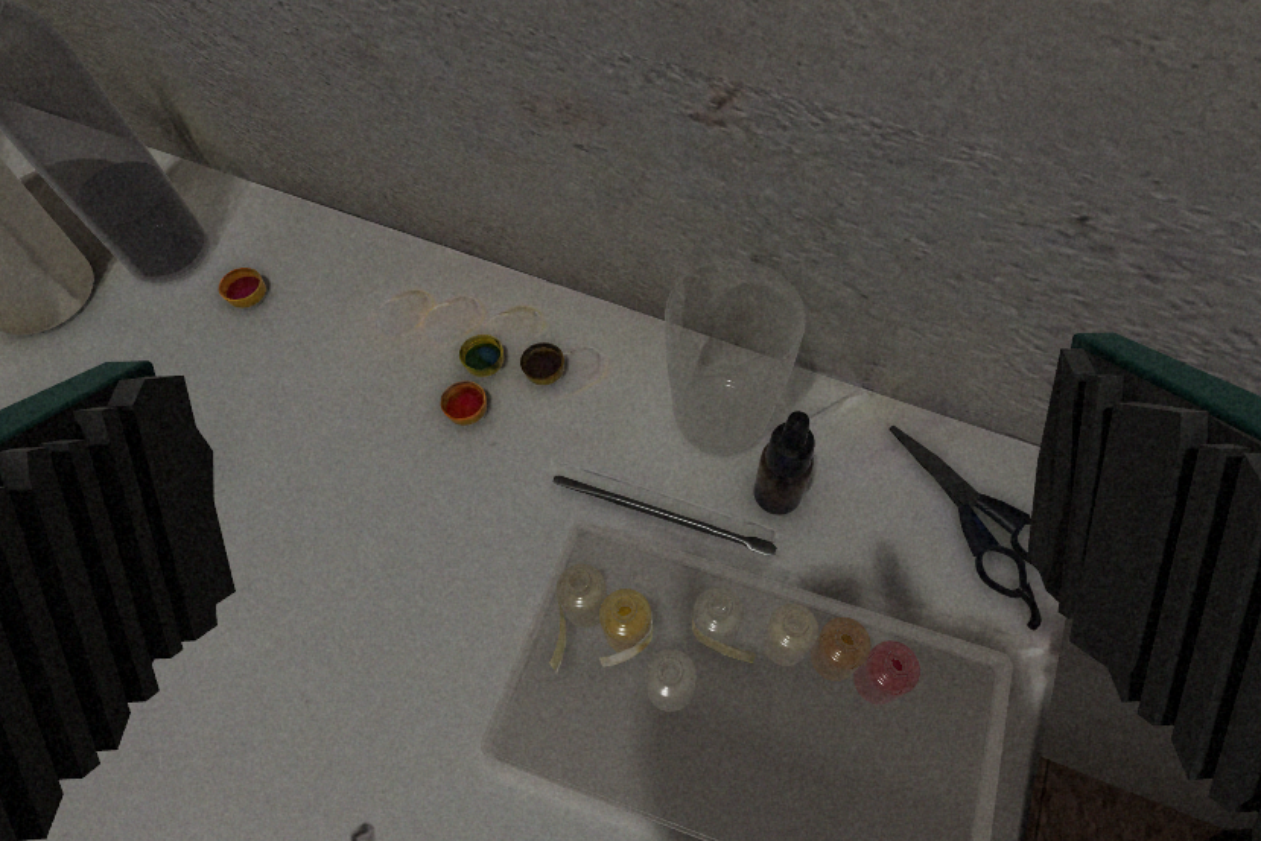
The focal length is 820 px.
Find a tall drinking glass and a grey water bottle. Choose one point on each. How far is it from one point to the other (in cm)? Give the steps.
Tall drinking glass: at (730, 353), depth ~ 48.6 cm
Grey water bottle: at (79, 116), depth ~ 43.5 cm
Gap across the image ~ 37.0 cm
Depth gap = 48.6 - 43.5 = 5.1 cm
Straight-line distance = sqrt(gap across the image**2 + depth gap**2) = sqrt(37.0**2 + 5.1**2) = 37.3 cm
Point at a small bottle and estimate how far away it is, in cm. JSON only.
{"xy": [834, 645], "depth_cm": 39.7}
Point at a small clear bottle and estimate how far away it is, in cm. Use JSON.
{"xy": [712, 625], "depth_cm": 40.4}
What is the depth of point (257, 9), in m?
0.413
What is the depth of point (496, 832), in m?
0.393
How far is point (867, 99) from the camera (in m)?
0.318
